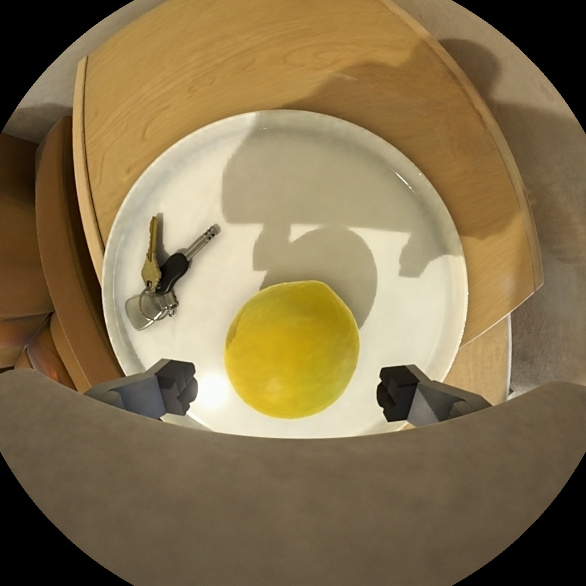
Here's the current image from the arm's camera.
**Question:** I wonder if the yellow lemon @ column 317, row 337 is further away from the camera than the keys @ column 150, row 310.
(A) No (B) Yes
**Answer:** (A)

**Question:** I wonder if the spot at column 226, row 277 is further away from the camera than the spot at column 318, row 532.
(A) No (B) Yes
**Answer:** (B)

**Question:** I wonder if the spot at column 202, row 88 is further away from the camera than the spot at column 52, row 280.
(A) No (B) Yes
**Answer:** (A)

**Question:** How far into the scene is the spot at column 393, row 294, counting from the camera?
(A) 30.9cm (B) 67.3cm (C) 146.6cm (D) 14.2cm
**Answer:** (D)

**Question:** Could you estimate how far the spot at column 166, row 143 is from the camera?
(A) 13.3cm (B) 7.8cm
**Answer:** (A)

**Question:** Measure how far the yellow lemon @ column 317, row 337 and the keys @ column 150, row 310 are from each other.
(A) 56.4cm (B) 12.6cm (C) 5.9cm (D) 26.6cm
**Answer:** (B)

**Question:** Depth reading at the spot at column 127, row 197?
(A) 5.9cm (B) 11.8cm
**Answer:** (B)

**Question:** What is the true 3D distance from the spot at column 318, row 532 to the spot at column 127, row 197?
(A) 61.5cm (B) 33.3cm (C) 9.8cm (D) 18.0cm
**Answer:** (D)

